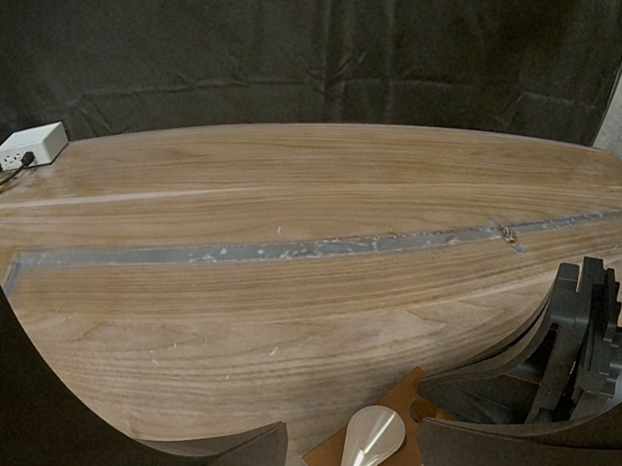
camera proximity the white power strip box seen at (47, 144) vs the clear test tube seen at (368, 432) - The clear test tube
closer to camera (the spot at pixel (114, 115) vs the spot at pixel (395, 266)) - The spot at pixel (395, 266)
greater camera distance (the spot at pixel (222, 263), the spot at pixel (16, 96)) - The spot at pixel (16, 96)
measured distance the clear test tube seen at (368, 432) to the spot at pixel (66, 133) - 641 millimeters
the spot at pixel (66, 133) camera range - 440 millimeters
